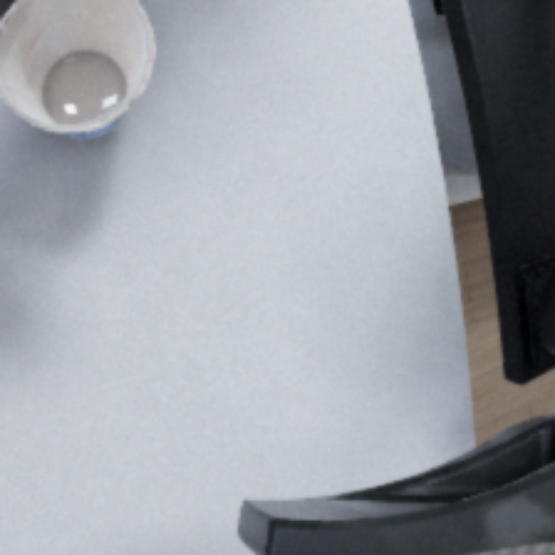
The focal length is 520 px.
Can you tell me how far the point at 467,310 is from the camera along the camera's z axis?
130.2 centimetres

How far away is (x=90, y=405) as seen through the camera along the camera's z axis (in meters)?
0.316

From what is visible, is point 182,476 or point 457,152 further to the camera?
point 457,152

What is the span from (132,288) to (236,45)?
172 millimetres

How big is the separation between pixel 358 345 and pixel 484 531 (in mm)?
310

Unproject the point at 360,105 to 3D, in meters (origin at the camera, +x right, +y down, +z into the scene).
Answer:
(0.059, -0.121, 0.346)

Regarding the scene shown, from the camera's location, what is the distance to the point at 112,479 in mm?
325

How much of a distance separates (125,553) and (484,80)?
43.0cm

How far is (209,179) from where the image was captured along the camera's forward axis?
0.322 meters

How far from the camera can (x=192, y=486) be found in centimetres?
34.2

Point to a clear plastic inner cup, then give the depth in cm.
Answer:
(33, 58), 24.0 cm

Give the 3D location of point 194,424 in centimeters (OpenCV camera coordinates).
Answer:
(-5.6, 10.0, 33.8)

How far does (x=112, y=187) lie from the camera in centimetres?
30.4

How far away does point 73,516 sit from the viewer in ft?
1.048

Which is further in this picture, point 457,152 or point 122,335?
point 457,152

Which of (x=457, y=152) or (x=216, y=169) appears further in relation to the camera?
(x=457, y=152)

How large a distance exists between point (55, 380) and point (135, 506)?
10.6cm

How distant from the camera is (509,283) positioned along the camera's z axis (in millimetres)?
359
